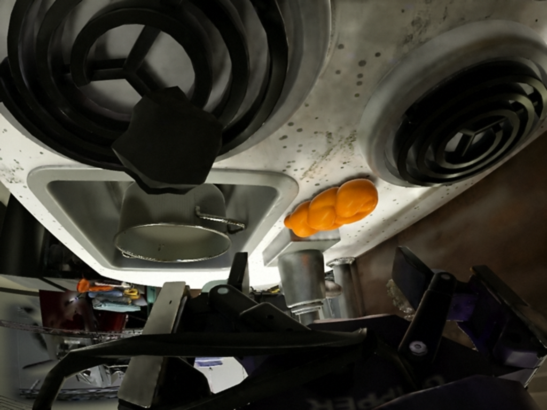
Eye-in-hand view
1. depth from camera for pixel (24, 155)
Give it in millimetres.
Approx. 112 millimetres
2. How far is it from the silver pot at (173, 222) over to pixel (512, 334) in millimetres?
Approx. 239 millimetres
3. Please determine how far apart the faucet at (305, 291) and the folded cloths at (109, 292) are. Give it in millimetres.
Approx. 1021 millimetres
